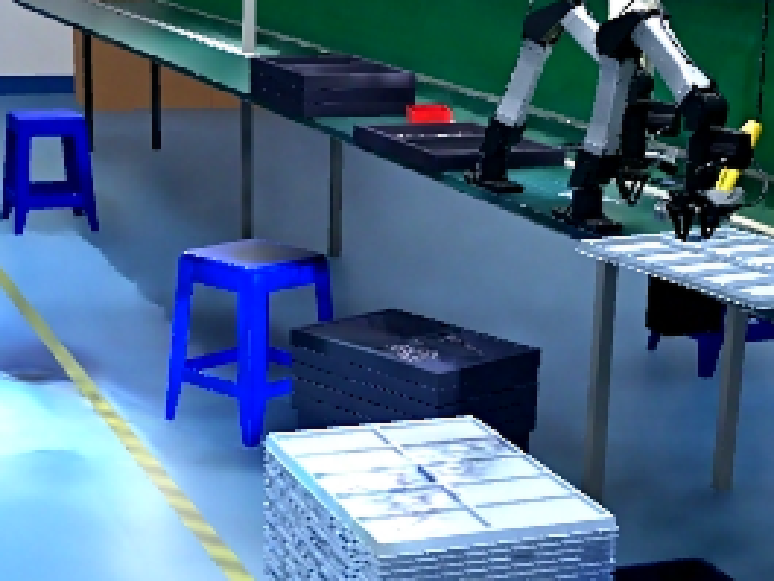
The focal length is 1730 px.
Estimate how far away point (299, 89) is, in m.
5.016
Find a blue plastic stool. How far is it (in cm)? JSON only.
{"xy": [267, 264], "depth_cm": 468.2}
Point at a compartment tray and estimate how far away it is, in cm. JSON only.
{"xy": [746, 272], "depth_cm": 311.8}
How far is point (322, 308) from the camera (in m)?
4.851
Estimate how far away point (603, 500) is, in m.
4.401
